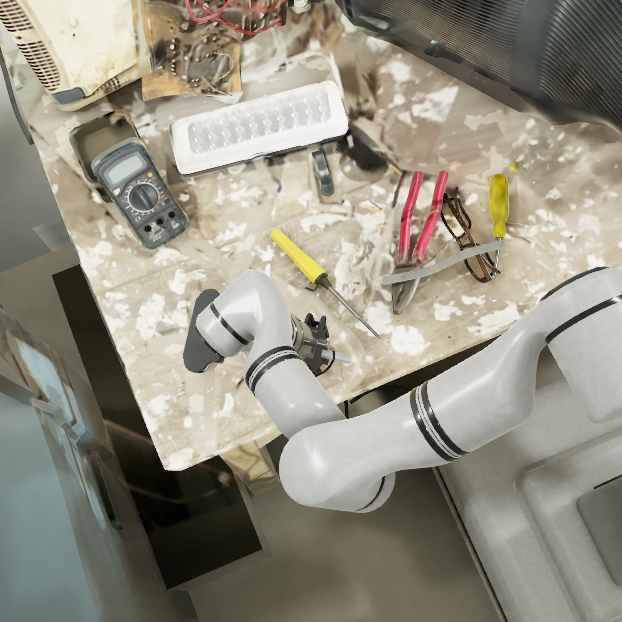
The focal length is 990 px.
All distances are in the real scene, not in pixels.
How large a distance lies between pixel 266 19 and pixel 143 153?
10.79 inches

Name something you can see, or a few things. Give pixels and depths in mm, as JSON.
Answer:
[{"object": "grey multimeter", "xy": [136, 196], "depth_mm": 1335}, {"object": "white led lamp", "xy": [192, 152], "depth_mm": 1396}, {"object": "red handled pliers", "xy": [437, 198], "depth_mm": 1361}, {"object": "yellow soldering iron", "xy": [291, 251], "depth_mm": 1368}]

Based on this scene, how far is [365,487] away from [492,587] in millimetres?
1017

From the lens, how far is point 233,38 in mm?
1404

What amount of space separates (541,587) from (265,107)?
914 millimetres

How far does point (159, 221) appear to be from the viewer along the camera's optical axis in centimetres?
136.2

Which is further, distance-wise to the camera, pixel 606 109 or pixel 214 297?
pixel 606 109

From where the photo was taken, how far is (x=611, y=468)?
1.669 m

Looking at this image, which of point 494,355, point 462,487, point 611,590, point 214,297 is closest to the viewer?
point 494,355

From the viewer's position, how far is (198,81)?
142.5cm

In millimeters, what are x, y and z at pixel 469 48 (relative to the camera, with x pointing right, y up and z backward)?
(214, 355, -1336)

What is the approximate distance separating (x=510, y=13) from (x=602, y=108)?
0.549 feet

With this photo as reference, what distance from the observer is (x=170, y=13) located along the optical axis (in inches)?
53.39

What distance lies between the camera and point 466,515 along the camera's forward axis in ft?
5.674

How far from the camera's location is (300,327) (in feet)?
3.705

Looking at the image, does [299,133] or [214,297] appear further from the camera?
[299,133]

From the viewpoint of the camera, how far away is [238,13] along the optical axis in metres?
1.369

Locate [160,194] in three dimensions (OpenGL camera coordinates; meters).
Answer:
(-0.206, 0.159, -1.347)
